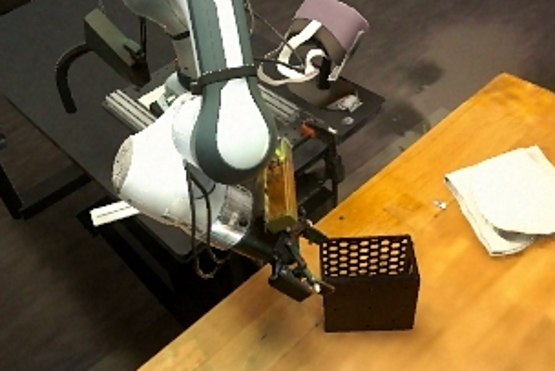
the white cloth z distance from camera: 102 centimeters
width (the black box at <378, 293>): 12 centimeters
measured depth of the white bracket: 118 centimeters
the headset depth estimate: 124 centimeters
